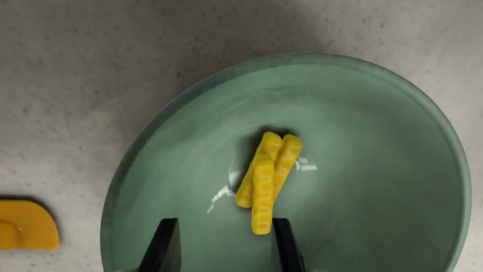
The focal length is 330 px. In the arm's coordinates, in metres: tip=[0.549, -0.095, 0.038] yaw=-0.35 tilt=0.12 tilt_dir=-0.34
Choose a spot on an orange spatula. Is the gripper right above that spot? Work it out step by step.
Orange spatula: at (33, 229)
Going straight down, the gripper lands at: (216, 159)
Gap right in the image ≈ -0.121 m
Gap up in the image ≈ -0.046 m
Image right, in the arm's axes = (cos(yaw), sin(yaw)) = (cos(-0.35), sin(-0.35)) = (0.939, -0.343)
Image up, in the arm's axes = (-sin(yaw), cos(yaw)) = (0.343, 0.939)
Move = gap right × image right + gap up × image up = -0.121 × (0.939, -0.343) + (-0.046) × (0.343, 0.939) = (-0.129, -0.002) m
New position = tip + move = (0.549, -0.095) + (-0.129, -0.002) = (0.420, -0.097) m
Distance to move = √((-0.129)² + (-0.002)²) = 0.129 m
Lined up (within 0.02 m)? 0.129 ≥ 0.02, so no
